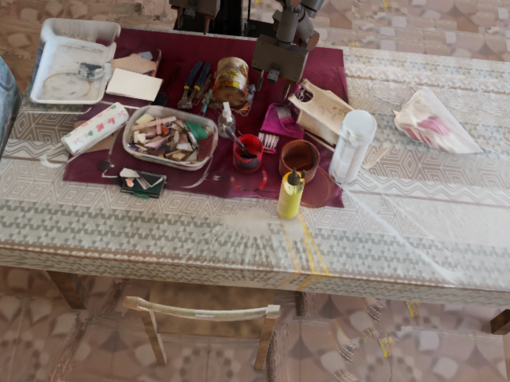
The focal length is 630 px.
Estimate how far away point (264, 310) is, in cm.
171.0
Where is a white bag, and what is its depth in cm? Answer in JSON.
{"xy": [442, 133], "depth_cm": 215.8}
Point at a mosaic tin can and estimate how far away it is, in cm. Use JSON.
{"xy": [231, 77], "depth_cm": 209.3}
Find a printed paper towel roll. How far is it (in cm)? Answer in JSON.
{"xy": [116, 116], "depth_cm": 203.7}
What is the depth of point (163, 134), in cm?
207.6
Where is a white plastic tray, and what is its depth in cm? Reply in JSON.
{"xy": [50, 64], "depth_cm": 216.4}
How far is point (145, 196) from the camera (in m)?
1.99
